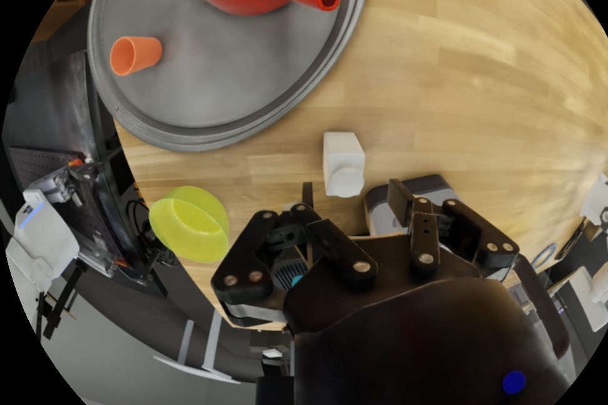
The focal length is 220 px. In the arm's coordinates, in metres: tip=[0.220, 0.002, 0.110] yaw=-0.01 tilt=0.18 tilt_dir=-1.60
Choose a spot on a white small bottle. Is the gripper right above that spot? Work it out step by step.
White small bottle: at (334, 153)
Spot straight below the gripper: (347, 177)
Gap right in the picture ≈ -0.010 m
Gap up in the picture ≈ 0.017 m
Picture right, in the arm's axes = (cos(yaw), sin(yaw)) = (cos(-0.01), sin(-0.01)) = (1.000, -0.010)
Picture up, in the arm's axes = (-sin(yaw), cos(yaw)) = (0.010, 1.000)
Move = gap right × picture right + gap up × picture up = -0.010 × (1.000, -0.010) + 0.017 × (0.010, 1.000) = (-0.010, 0.017) m
Target = tip + move = (0.220, 0.002) + (-0.010, 0.017) = (0.210, 0.019) m
Length of the move = √((-0.010)² + 0.017²) = 0.01972 m
Lined up (within 0.02 m)? 0.01972 < 0.02, so yes
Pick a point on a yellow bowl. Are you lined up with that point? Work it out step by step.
Yellow bowl: at (198, 230)
Spot straight below the gripper: (347, 177)
Gap right in the picture ≈ -0.215 m
Gap up in the picture ≈ -0.126 m
Picture right, in the arm's axes = (cos(yaw), sin(yaw)) = (cos(-0.01), sin(-0.01)) = (1.000, -0.010)
Picture up, in the arm's axes = (-sin(yaw), cos(yaw)) = (0.010, 1.000)
Move = gap right × picture right + gap up × picture up = -0.215 × (1.000, -0.010) + (-0.126) × (0.010, 1.000) = (-0.216, -0.124) m
Target = tip + move = (0.220, 0.002) + (-0.216, -0.124) = (0.004, -0.122) m
Length of the move = √((-0.216)² + (-0.124)²) = 0.249 m
Lined up (within 0.02 m)? 0.249 ≥ 0.02, so no
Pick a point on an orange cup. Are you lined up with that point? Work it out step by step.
Orange cup: at (146, 49)
Spot straight below the gripper: (347, 177)
Gap right in the picture ≈ -0.183 m
Gap up in the picture ≈ 0.135 m
Picture right, in the arm's axes = (cos(yaw), sin(yaw)) = (cos(-0.01), sin(-0.01)) = (1.000, -0.010)
Picture up, in the arm's axes = (-sin(yaw), cos(yaw)) = (0.010, 1.000)
Move = gap right × picture right + gap up × picture up = -0.183 × (1.000, -0.010) + 0.135 × (0.010, 1.000) = (-0.182, 0.137) m
Target = tip + move = (0.220, 0.002) + (-0.182, 0.137) = (0.038, 0.139) m
Length of the move = √((-0.182)² + 0.137²) = 0.228 m
Lined up (within 0.02 m)? 0.228 ≥ 0.02, so no
